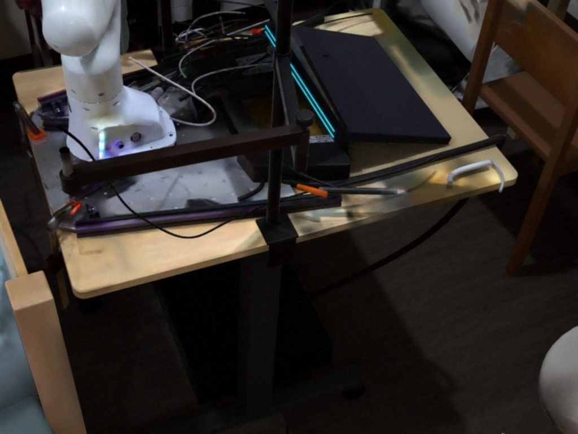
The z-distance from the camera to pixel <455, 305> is 2.7 metres.
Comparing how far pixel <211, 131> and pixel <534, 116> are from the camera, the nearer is pixel <211, 131>.
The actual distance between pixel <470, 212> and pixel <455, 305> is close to 0.4 metres.
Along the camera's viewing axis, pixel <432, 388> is 2.5 metres out.
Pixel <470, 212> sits 3.0 metres from the camera.
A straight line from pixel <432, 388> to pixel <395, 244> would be 0.6 metres long.
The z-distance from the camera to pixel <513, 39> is 2.5 metres.
